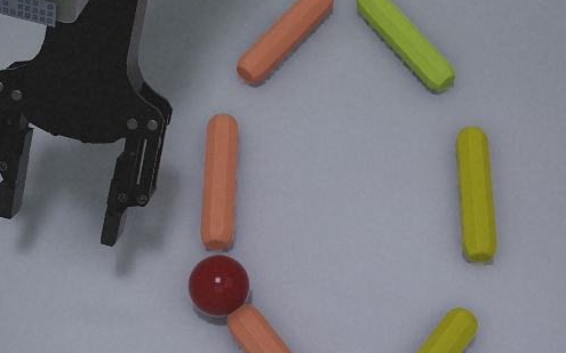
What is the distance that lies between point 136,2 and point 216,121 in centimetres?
13.1

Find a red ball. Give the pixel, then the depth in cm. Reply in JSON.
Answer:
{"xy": [206, 286], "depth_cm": 56.0}

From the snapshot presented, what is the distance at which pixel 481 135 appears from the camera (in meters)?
0.629

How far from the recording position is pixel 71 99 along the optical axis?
20.67 inches

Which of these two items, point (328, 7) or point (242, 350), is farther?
point (328, 7)

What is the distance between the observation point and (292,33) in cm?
66.1

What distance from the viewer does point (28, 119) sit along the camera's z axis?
1.739 feet

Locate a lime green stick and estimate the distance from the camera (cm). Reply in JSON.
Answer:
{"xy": [405, 33], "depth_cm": 66.2}

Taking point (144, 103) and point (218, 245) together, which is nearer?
point (144, 103)

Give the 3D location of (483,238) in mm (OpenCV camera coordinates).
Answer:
(113, 35, 596)

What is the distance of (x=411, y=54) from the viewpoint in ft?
2.163

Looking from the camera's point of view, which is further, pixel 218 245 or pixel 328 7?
pixel 328 7

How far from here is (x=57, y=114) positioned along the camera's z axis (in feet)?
1.732

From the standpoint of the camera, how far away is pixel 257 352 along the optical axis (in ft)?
1.835

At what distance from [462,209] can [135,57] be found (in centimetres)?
21.0

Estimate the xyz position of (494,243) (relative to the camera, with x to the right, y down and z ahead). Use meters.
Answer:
(0.120, 0.038, 0.598)

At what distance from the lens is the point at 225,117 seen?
627 millimetres

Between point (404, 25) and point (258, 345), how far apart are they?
232 millimetres

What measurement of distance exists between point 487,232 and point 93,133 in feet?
0.751
